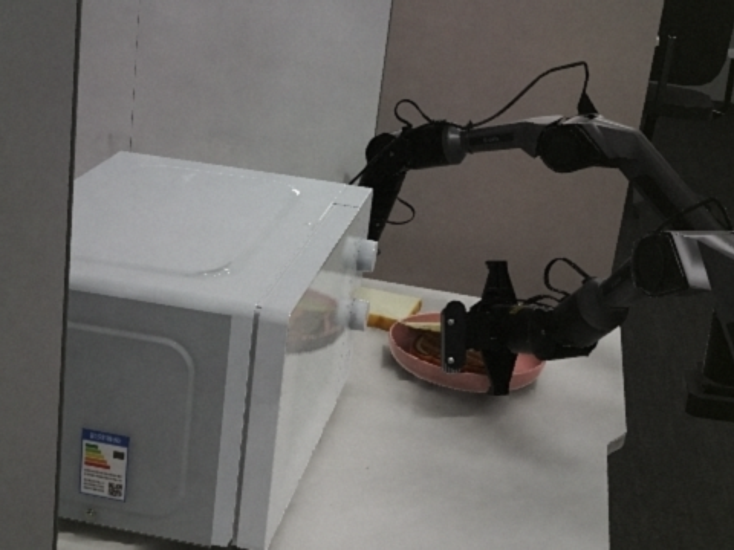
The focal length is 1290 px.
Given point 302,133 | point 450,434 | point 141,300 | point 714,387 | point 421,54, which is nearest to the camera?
point 141,300

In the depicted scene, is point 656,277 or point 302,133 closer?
point 656,277

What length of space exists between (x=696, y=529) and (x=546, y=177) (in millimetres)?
891

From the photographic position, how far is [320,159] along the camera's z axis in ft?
6.442

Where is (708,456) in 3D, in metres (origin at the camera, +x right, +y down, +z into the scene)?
(0.867, 0.460, 3.276)

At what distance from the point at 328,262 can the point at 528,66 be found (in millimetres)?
1433

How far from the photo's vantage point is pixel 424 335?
67.88 inches

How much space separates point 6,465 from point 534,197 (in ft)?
6.649

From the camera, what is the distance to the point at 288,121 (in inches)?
76.75

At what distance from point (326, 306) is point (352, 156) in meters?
0.682

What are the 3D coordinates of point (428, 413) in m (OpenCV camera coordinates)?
(0.075, 0.167, 1.556)

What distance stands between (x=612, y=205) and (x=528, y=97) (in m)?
0.289

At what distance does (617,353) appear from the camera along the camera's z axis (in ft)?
5.963

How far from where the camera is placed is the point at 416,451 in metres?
1.457

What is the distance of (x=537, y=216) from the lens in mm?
2694

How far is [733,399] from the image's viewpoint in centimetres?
161.3

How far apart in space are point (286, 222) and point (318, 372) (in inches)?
6.31

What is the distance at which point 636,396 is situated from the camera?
3581 millimetres

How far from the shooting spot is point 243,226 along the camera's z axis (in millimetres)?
1307

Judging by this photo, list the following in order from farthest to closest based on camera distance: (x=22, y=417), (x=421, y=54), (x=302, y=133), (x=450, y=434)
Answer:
(x=421, y=54), (x=302, y=133), (x=450, y=434), (x=22, y=417)

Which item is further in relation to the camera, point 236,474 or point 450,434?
point 450,434

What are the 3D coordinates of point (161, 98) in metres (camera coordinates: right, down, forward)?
(-0.312, -0.268, 1.956)
